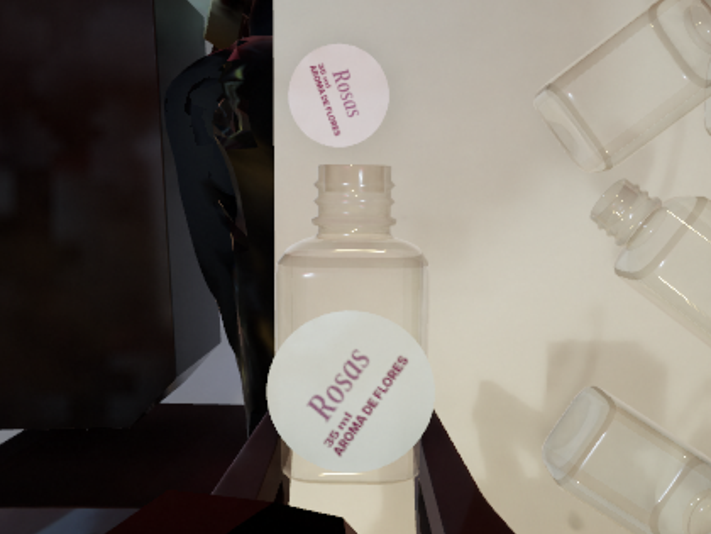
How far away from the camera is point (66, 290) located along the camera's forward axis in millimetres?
787

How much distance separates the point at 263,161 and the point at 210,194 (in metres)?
0.083

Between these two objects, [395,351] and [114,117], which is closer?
[395,351]

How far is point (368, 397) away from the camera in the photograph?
0.378 feet

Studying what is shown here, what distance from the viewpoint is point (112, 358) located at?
0.792 metres

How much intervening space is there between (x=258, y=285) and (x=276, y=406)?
26.6cm

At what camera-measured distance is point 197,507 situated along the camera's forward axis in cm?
1.7

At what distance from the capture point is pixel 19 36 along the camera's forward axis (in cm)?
76.3

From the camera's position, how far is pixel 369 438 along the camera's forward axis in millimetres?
116

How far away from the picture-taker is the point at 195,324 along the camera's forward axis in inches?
34.31

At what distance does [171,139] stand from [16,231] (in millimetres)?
459

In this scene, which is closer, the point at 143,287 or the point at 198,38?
the point at 143,287

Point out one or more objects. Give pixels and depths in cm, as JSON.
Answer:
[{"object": "round white label", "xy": [341, 378], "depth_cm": 11.5}, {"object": "clear bottle", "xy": [342, 267], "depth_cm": 11.3}]

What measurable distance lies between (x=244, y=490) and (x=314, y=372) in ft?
0.077

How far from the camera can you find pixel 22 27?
0.762m

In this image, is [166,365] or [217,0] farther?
[166,365]

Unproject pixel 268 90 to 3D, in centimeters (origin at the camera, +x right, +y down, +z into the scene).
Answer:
(-4.7, -9.5, 35.2)

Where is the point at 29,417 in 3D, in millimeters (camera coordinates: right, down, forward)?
(-401, 186, 804)
